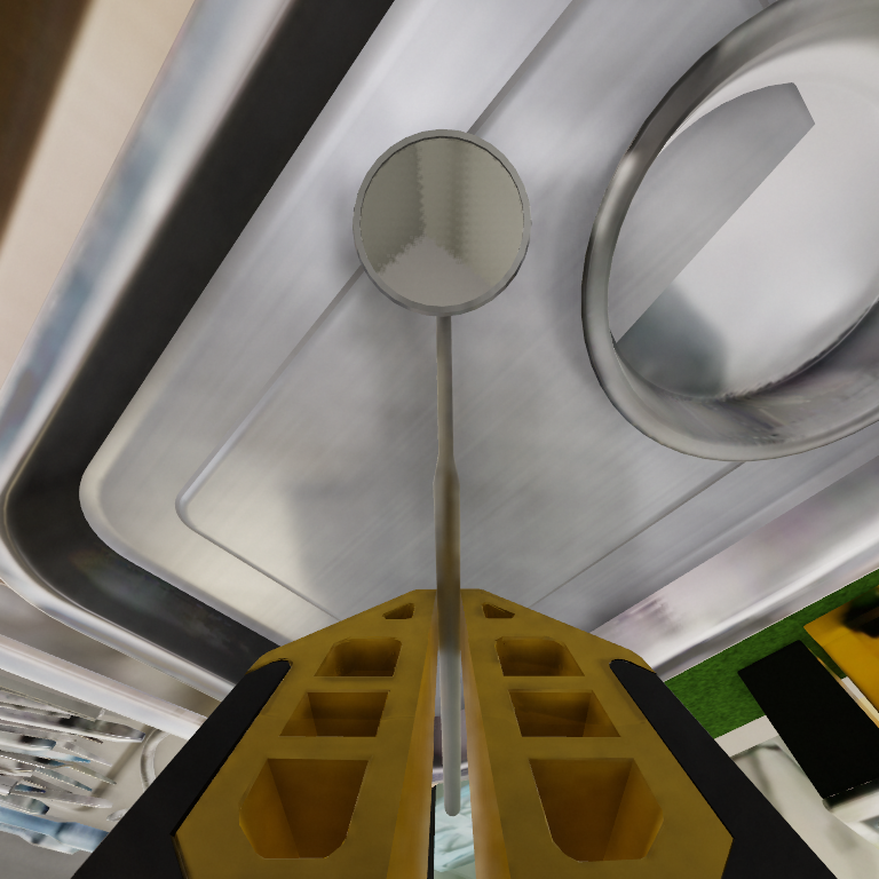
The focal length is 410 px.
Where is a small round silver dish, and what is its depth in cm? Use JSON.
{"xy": [773, 299], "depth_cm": 9.5}
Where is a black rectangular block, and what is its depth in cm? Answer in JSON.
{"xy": [792, 681], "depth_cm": 115.2}
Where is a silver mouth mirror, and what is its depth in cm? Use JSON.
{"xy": [428, 258], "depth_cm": 5.1}
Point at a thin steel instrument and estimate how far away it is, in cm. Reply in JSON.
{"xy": [71, 726], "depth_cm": 16.3}
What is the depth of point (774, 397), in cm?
10.2
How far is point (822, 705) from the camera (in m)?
1.08
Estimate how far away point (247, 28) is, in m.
0.06
